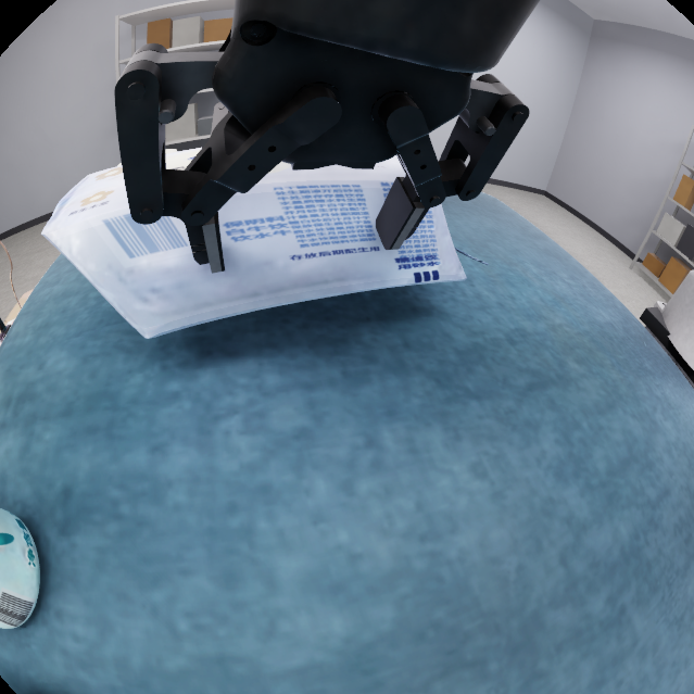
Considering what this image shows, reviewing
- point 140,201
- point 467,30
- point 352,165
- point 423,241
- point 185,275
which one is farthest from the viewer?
point 423,241

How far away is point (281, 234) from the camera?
0.165 metres

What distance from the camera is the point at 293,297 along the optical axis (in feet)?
0.590

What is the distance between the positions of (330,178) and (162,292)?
4.21 inches

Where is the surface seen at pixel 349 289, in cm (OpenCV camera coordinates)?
(0.1, -3.4, 19.1)

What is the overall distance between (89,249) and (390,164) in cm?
17.9

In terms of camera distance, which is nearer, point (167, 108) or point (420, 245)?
point (167, 108)

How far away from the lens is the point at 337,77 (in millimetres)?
71

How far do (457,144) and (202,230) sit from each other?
0.119 metres

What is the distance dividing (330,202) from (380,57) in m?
0.102

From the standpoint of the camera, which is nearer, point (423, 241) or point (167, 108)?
point (167, 108)

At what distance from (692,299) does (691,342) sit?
0.057 metres

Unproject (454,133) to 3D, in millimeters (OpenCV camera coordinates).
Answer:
(47, -98, 122)

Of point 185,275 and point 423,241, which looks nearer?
point 185,275

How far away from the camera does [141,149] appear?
0.070 metres

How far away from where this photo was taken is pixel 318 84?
2.79 inches

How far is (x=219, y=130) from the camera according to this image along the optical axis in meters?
0.095

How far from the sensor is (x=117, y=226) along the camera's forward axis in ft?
0.433

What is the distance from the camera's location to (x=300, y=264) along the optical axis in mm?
175

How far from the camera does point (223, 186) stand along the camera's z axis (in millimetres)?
97

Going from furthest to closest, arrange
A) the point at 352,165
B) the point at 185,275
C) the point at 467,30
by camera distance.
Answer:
the point at 185,275
the point at 352,165
the point at 467,30

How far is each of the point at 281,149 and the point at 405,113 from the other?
38 mm

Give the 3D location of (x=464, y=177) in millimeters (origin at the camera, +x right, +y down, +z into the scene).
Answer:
(52, -77, 128)
